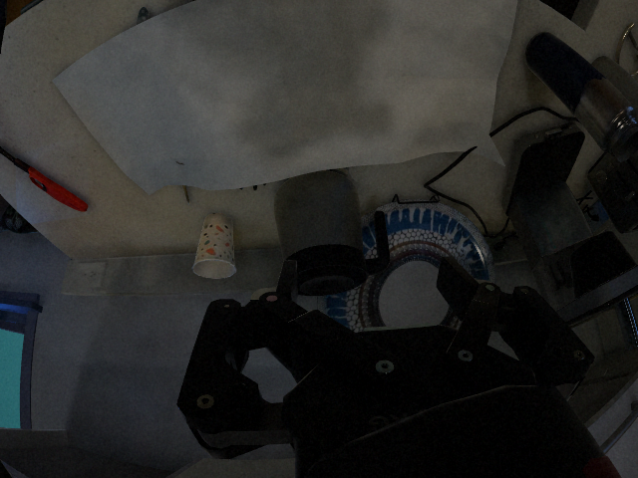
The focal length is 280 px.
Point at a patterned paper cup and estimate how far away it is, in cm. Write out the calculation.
Position in the image: (219, 251)
Edge pixels: (198, 245), (233, 245)
Apparent span = 233 - 198 = 35 px
True span ≈ 6.6 cm
Depth = focal length · true span / apparent span = 280 · 6.6 / 35 = 52.8 cm
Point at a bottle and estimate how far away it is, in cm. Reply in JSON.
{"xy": [588, 86], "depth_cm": 17.7}
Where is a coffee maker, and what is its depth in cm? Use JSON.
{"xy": [531, 207], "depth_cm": 49.4}
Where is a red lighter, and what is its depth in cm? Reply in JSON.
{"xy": [59, 190], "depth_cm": 36.5}
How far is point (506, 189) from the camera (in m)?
0.530
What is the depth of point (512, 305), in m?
0.107
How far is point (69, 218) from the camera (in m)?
0.458
